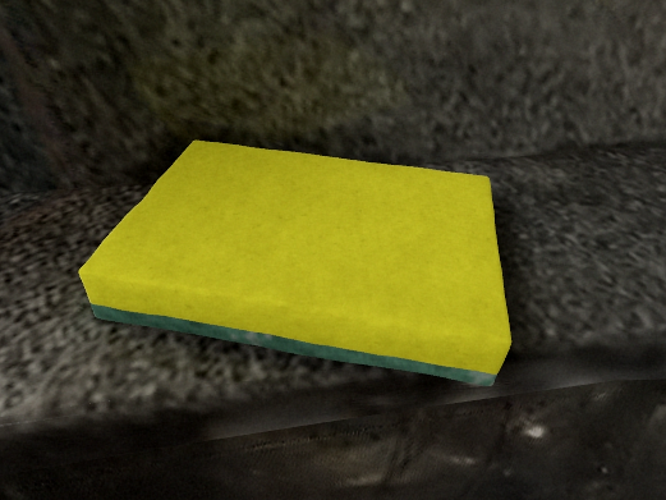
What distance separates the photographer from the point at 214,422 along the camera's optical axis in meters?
0.121

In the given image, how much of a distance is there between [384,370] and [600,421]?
117mm

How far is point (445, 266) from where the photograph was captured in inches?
5.00

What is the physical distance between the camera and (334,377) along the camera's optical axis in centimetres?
12.1

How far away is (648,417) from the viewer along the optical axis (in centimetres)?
18.5

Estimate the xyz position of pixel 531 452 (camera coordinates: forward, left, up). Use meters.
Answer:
(0.196, -0.080, -0.081)

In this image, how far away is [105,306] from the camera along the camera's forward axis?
12.7 cm

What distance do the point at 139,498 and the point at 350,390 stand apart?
8.6 centimetres

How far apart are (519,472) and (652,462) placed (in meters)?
0.053

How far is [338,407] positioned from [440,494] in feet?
0.337

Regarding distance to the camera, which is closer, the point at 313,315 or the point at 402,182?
the point at 313,315

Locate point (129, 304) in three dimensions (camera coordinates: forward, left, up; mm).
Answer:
(124, 52, -14)

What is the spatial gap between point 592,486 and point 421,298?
163 mm

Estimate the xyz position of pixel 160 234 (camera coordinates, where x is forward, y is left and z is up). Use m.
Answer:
(0.133, 0.047, 0.004)

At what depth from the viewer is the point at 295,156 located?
0.169 metres

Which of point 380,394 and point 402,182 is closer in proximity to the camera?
point 380,394

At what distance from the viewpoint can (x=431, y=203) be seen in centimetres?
15.0

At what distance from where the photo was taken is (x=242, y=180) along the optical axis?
15.5cm

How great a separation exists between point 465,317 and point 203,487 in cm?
10.8

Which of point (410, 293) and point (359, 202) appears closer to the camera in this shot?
point (410, 293)

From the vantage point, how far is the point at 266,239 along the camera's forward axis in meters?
0.133
